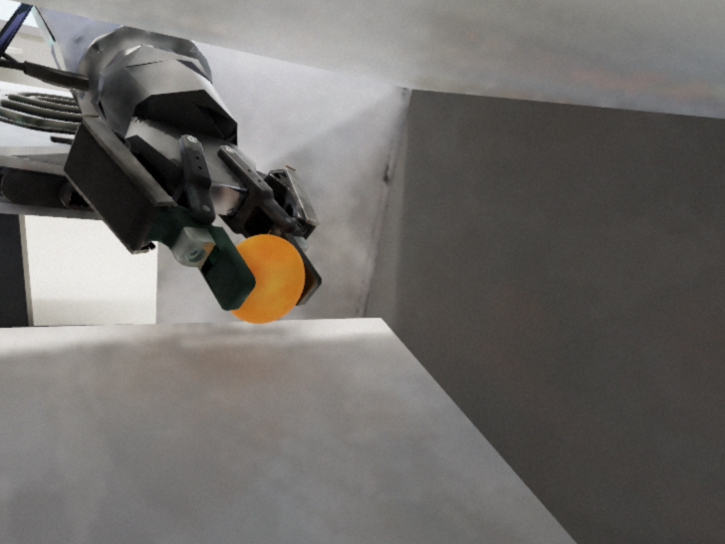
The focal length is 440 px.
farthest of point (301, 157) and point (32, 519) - Point (301, 157).
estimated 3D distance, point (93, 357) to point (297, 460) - 4.7 inches.
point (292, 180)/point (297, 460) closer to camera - Point (297, 460).
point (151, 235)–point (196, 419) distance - 3.4 inches.
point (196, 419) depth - 7.6 inches.
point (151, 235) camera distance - 8.0 inches.
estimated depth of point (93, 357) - 8.6 inches.
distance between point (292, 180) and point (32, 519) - 8.5 inches.
